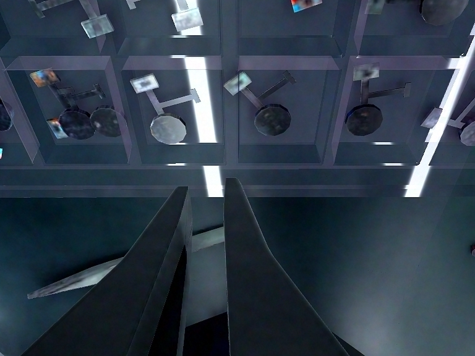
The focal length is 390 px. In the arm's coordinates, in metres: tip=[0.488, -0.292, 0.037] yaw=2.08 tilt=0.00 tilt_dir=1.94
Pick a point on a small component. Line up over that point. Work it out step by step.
Small component: at (85, 123)
Going straight down, the gripper lands at: (214, 105)
Offset right in the picture ≈ -0.045 m
Offset up in the picture ≈ -0.005 m
Picture right, in the arm's axes = (cos(yaw), sin(yaw)) = (cos(2.08), sin(2.08)) = (-0.487, 0.873)
Picture up, in the arm's axes = (-sin(yaw), cos(yaw)) = (-0.873, -0.487)
Move = offset right * picture right + offset up * picture up = -0.045 * (-0.487, 0.873) + (-0.005) * (-0.873, -0.487) = (0.026, -0.037) m
New position = tip + move = (0.488, -0.292) + (0.026, -0.037) = (0.514, -0.329) m
Distance to move = sqrt(0.026^2 + (-0.037)^2) = 0.045 m
Lined up already (within 0.02 m)? 0.045 >= 0.02, so no
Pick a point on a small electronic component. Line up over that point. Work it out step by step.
Small electronic component: at (280, 115)
Going straight down, the gripper lands at: (214, 105)
Offset right in the picture ≈ 0.023 m
Offset up in the picture ≈ -0.002 m
Picture right, in the arm's axes = (cos(yaw), sin(yaw)) = (cos(2.08), sin(2.08)) = (-0.487, 0.873)
Picture up, in the arm's axes = (-sin(yaw), cos(yaw)) = (-0.873, -0.487)
Move = offset right * picture right + offset up * picture up = 0.023 * (-0.487, 0.873) + (-0.002) * (-0.873, -0.487) = (-0.009, 0.021) m
New position = tip + move = (0.488, -0.292) + (-0.009, 0.021) = (0.479, -0.271) m
Distance to move = sqrt((-0.009)^2 + 0.021^2) = 0.023 m
Lined up already (within 0.02 m)? 0.023 >= 0.02, so no
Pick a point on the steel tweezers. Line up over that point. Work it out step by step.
Steel tweezers: at (70, 282)
Going straight down, the gripper lands at: (214, 105)
Offset right in the picture ≈ -0.079 m
Offset up in the picture ≈ -0.105 m
Picture right, in the arm's axes = (cos(yaw), sin(yaw)) = (cos(2.08), sin(2.08)) = (-0.487, 0.873)
Picture up, in the arm's axes = (-sin(yaw), cos(yaw)) = (-0.873, -0.487)
Move = offset right * picture right + offset up * picture up = -0.079 * (-0.487, 0.873) + (-0.105) * (-0.873, -0.487) = (0.130, -0.018) m
New position = tip + move = (0.488, -0.292) + (0.130, -0.018) = (0.618, -0.310) m
Distance to move = sqrt(0.130^2 + (-0.018)^2) = 0.131 m
Lined up already (within 0.02 m)? 0.131 >= 0.02, so no
